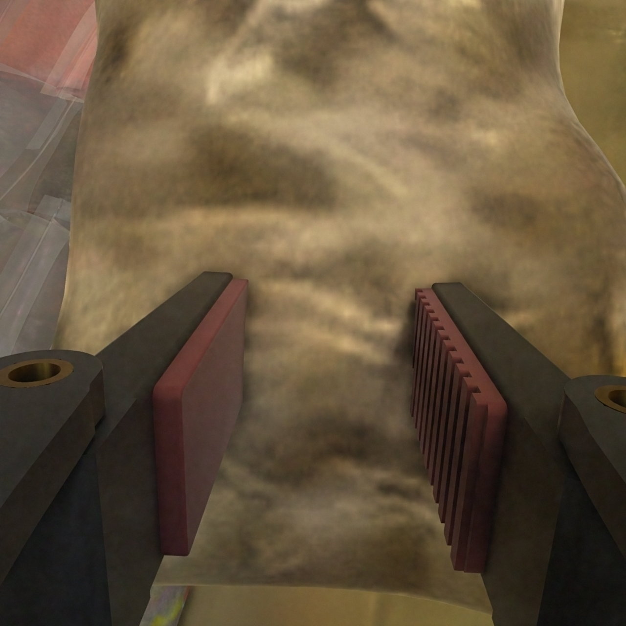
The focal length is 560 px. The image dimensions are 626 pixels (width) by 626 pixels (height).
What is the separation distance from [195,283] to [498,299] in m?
0.055

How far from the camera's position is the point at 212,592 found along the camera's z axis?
0.360 metres

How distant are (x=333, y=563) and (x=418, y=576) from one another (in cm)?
1.8

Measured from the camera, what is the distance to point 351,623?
346mm

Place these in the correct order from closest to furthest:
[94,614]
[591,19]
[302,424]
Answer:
[94,614] < [302,424] < [591,19]

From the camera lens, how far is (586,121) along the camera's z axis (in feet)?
1.599

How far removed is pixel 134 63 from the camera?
4.52 inches

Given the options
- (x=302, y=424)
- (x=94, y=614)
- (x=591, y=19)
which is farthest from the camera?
(x=591, y=19)

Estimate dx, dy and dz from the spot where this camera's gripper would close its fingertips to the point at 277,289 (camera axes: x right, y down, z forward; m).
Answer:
(-0.010, -0.003, -0.022)

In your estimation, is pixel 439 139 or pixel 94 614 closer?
pixel 94 614

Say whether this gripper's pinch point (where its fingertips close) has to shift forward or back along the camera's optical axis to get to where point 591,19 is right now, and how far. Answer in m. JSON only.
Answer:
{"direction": "forward", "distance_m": 0.412}

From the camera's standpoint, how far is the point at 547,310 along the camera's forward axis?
0.339ft

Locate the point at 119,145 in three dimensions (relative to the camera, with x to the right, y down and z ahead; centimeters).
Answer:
(-3.9, -3.4, 11.2)

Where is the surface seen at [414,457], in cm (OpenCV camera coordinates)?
(1.9, 2.7, 10.3)

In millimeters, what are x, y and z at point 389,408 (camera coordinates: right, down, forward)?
(14, 17, 101)

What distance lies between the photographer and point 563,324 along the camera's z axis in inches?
4.09

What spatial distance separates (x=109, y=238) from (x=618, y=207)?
99 millimetres

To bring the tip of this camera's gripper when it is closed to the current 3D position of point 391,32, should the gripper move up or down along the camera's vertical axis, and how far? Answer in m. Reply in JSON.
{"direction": "up", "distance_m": 0.054}

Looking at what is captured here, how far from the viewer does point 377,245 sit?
102 mm

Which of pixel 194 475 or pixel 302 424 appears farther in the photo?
pixel 302 424

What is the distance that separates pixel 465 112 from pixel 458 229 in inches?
0.98

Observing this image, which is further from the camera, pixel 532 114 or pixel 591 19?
pixel 591 19

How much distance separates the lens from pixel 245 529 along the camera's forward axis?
110mm

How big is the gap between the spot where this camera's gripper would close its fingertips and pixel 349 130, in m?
0.038

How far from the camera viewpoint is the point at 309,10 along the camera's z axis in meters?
0.112

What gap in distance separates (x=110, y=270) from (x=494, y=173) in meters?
0.077

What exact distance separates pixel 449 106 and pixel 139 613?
9.9 centimetres
